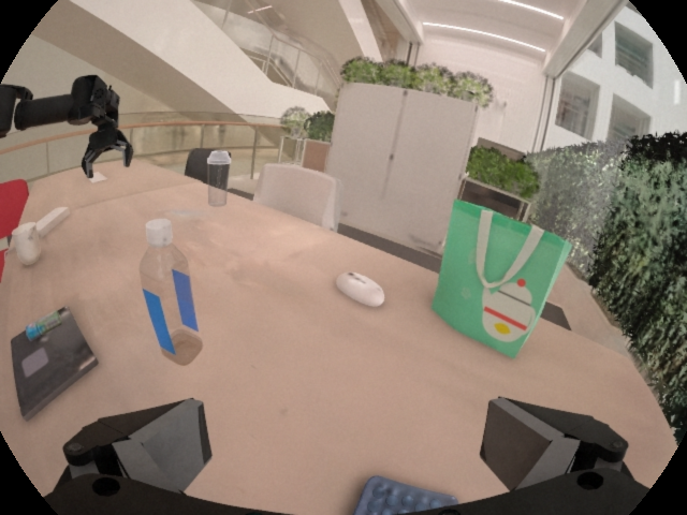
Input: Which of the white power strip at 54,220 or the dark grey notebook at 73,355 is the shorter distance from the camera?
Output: The dark grey notebook
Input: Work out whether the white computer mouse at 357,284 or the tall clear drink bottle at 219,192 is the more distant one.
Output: The tall clear drink bottle
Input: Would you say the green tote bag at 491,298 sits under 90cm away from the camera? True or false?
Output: True
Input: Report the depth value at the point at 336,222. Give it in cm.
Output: About 104cm
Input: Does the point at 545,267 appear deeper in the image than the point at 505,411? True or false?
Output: True
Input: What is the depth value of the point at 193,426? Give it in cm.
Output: About 7cm
